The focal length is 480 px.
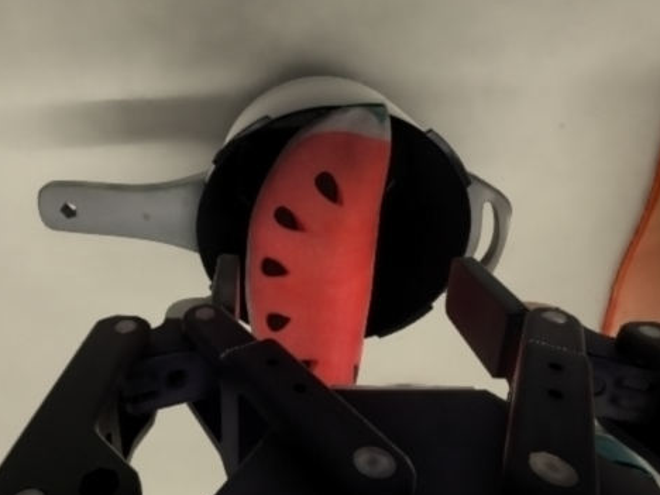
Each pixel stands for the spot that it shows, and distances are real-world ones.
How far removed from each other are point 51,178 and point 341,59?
177mm

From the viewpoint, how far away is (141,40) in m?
0.225

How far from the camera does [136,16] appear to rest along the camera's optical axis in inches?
8.61

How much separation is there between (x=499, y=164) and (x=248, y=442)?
0.790 feet

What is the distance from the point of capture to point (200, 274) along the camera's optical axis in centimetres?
30.6

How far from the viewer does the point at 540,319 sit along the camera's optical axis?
0.127 metres

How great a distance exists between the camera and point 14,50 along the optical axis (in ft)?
0.710

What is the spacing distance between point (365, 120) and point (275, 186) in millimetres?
44

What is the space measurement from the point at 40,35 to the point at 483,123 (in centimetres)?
23.8

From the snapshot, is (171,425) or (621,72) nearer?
(621,72)

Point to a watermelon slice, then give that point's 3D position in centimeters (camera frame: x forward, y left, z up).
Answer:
[337,155], at (17.5, -0.2, 3.3)

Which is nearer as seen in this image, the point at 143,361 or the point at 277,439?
the point at 277,439

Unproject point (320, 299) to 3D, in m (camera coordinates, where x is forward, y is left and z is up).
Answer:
(0.185, 0.005, -0.019)

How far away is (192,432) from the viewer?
1.276 ft

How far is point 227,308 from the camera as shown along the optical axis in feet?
0.408

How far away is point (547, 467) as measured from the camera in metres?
0.077

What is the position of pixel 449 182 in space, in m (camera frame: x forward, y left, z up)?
(0.217, -0.049, 0.028)

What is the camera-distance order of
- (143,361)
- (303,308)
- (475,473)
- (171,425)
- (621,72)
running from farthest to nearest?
(171,425), (621,72), (303,308), (143,361), (475,473)
